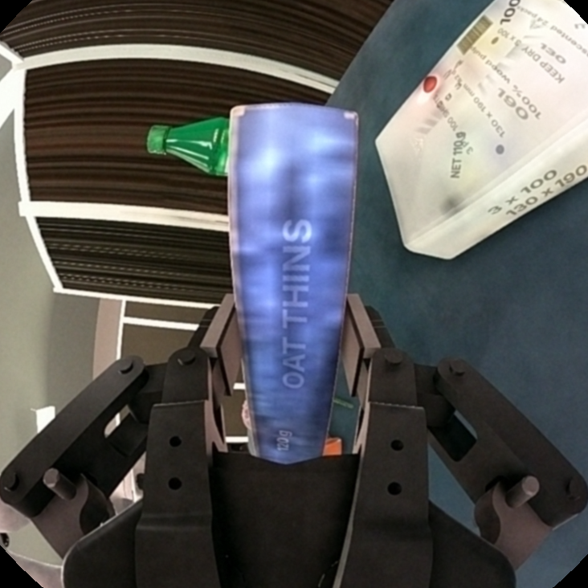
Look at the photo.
Checking: how far is point (354, 152) from my camera right now (cm)?
7.4 cm
Quick one: depth of point (340, 176) (cm)?
7.7 cm
Checking: how far is point (246, 569) from my camera right now (cm)?
2.6 cm
